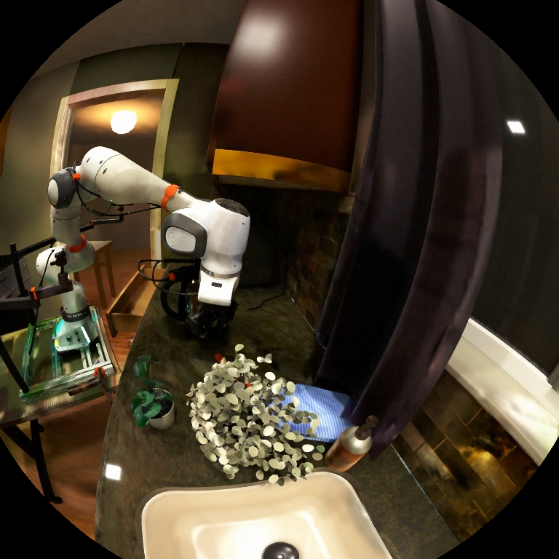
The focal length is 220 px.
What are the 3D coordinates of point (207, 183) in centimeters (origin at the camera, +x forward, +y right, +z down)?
(129.2, -47.1, -62.2)

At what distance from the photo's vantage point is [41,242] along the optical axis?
0.604 metres

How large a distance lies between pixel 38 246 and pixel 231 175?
1.029 meters

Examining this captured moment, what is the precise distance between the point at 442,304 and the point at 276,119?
1.823 ft

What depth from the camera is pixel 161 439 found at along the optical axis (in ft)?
1.076

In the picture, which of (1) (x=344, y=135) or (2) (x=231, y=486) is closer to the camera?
(2) (x=231, y=486)

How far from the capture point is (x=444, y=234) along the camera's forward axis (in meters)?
0.253

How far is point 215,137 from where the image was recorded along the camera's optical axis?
45.9 centimetres

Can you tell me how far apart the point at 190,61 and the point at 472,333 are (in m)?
1.948

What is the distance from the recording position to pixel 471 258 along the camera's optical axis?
212 mm

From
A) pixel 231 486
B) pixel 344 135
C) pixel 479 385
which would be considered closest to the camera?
pixel 479 385

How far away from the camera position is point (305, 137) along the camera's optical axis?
1.661 ft

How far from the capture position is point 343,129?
0.517 metres

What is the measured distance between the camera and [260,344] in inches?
27.36

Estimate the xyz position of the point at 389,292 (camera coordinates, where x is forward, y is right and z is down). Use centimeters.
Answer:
(40.1, 21.9, 2.5)

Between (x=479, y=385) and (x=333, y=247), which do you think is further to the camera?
(x=333, y=247)

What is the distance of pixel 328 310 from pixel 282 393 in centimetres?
26.0
